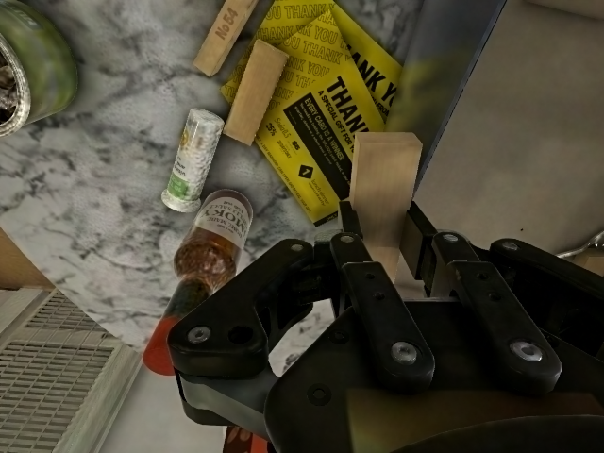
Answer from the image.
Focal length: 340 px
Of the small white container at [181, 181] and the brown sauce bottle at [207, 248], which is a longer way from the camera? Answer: small white container
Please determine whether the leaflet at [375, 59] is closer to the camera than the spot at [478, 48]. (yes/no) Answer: no
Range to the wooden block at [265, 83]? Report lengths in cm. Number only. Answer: 26.0
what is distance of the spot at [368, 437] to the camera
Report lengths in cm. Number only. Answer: 6.2
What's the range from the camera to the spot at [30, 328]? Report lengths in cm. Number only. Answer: 110.8
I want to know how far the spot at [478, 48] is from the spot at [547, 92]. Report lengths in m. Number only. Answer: 0.166
